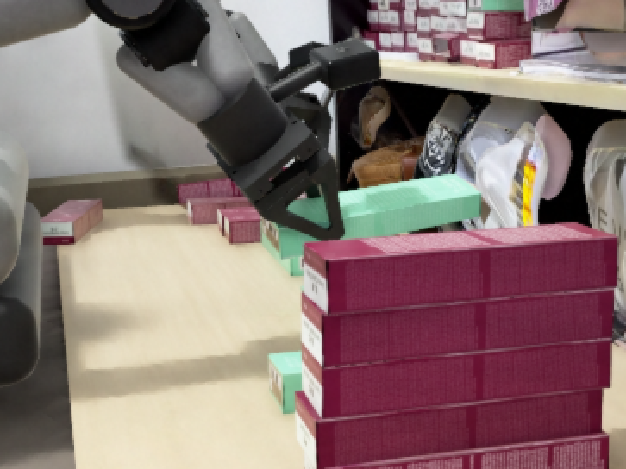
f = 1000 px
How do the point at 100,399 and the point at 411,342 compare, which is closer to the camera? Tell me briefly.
The point at 411,342 is the nearer one.
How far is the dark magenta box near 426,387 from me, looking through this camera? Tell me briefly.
Somewhere near 54.6 cm.
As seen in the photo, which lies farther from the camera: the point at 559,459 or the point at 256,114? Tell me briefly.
It would be the point at 256,114.
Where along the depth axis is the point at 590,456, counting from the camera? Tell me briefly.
About 57.6 cm.
